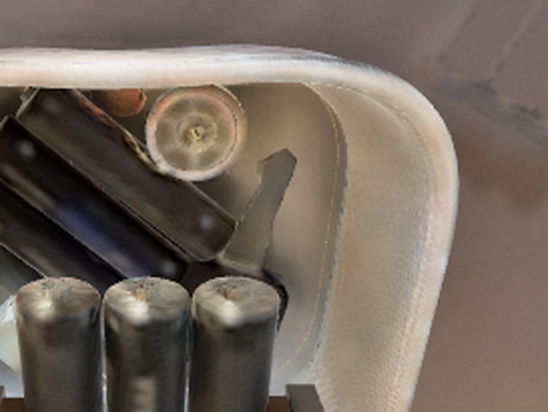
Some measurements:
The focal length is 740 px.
Quick check: how far is the small bobbin near [213, 115] from the battery near [211, 222]? Reply in plain English.
~0.8 in
Quick check: how far is pixel [117, 147] from pixel [352, 396]? Reply in plain English.
~2.4 in
Quick check: how far is pixel [175, 294] from pixel [249, 354]? Reply in plain English.
~0.4 in
Quick check: how far is pixel [79, 203] from pixel [155, 75]? Reply in plain English.
~1.7 in
How far into the scene is pixel [51, 127], counting from the camera? Reply in plain English.
It's about 4.7 in away.
